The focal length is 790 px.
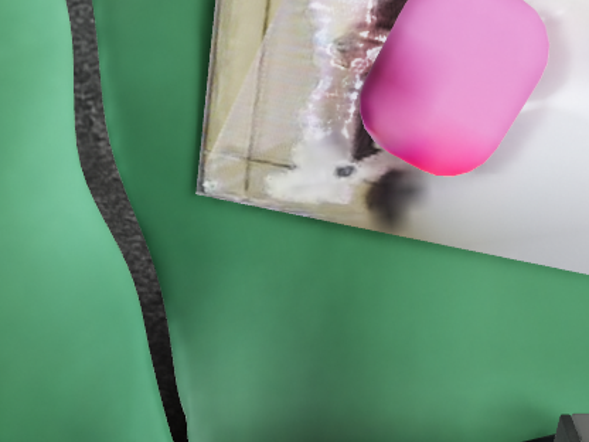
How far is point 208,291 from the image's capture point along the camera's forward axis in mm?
511

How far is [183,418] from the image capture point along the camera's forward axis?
1.019 meters

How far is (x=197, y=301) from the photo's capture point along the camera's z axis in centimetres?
51.0

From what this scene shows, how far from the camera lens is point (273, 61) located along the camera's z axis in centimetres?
44.5

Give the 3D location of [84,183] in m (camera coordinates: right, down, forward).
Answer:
(-0.117, -0.021, 0.440)

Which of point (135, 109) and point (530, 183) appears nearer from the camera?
point (530, 183)

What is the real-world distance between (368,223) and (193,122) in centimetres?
12.2

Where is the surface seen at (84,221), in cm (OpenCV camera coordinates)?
(-11.6, 0.0, 43.6)

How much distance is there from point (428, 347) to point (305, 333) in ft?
0.265

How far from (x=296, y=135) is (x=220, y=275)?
4.37 inches

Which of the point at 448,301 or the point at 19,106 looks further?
the point at 448,301

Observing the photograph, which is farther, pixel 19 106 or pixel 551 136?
pixel 551 136

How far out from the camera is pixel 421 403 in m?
0.504

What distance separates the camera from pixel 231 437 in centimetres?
52.2

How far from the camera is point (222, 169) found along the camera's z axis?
47.4 centimetres

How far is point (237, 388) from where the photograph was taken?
527 millimetres

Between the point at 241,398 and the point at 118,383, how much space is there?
0.107 m
